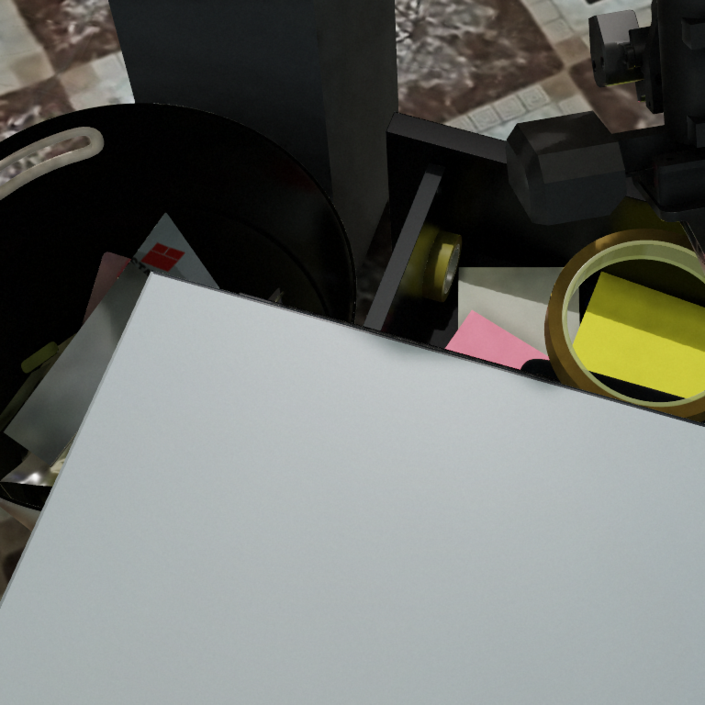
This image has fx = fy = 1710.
Quick one: depth of the point at (37, 171)? Use mm. Leave out the unit. 1084
Quick one: depth of the small tape roll at (444, 274)? Use mm. Leave out the unit. 1058
Quick one: depth of the point at (251, 256)? Use mm. Leave out the unit. 1151
